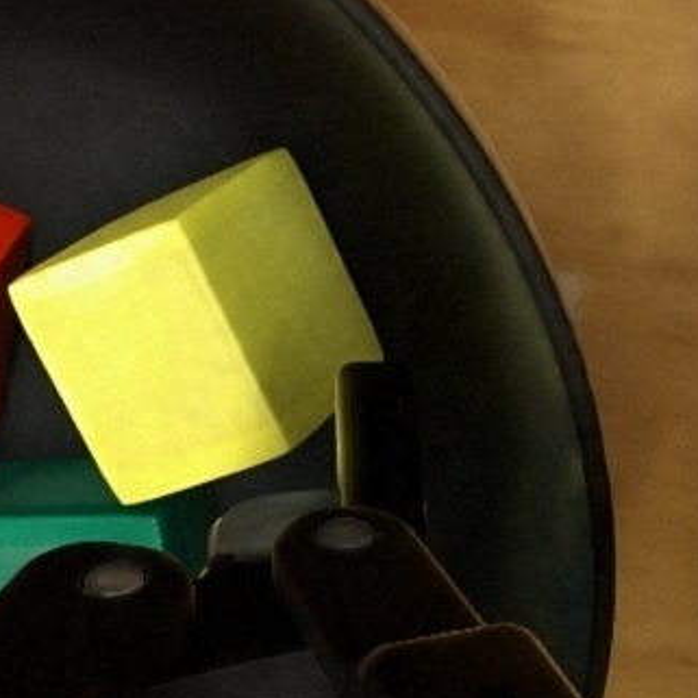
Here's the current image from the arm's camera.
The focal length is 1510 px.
From the lens, the yellow block located at (212, 351) is about 190 millimeters away.
Between pixel (127, 449) and pixel (605, 520), the object deeper in the scene is pixel (127, 449).
In camera coordinates, pixel (453, 264) has a depth of 201 millimeters.
The picture puts pixel (131, 118) at a depth of 213 millimeters.
The picture puts pixel (538, 40) at a depth of 201 millimeters.
Pixel (462, 396) is at a depth of 209 millimeters.
The yellow block located at (212, 351) and pixel (462, 396) are 38 millimeters apart.
